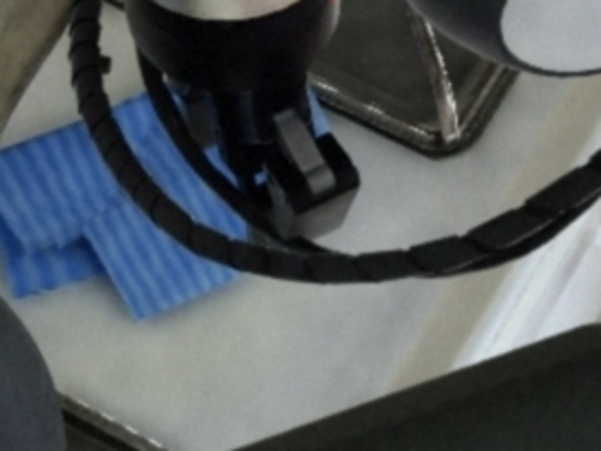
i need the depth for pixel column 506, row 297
1043 mm
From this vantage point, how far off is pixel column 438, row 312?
1039 mm
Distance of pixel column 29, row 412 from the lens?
959 mm
